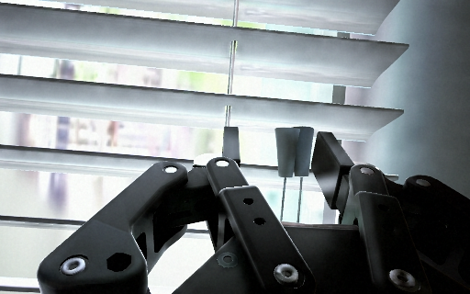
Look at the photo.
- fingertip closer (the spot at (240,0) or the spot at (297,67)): the spot at (297,67)
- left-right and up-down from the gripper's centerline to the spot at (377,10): right by 8.7 cm, then up by 6.0 cm
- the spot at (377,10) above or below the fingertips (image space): above
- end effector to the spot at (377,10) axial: 10.9 cm
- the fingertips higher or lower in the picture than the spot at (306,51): lower
